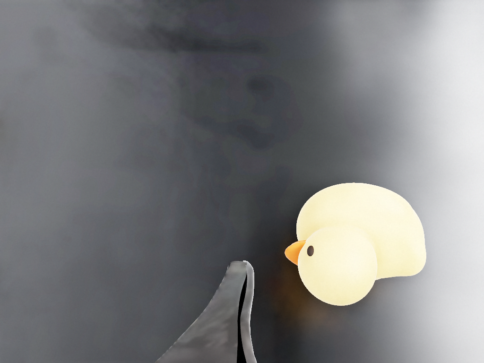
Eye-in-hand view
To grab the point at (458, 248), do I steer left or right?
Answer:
right
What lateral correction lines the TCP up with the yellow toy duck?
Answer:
0.7 cm to the left
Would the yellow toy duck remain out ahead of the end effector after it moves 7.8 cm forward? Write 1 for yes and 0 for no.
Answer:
0
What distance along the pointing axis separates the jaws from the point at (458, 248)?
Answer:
about 7.5 cm
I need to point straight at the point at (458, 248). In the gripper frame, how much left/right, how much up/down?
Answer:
5.7 cm to the right, 2.8 cm down
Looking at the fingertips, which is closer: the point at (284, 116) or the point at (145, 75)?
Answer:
the point at (284, 116)
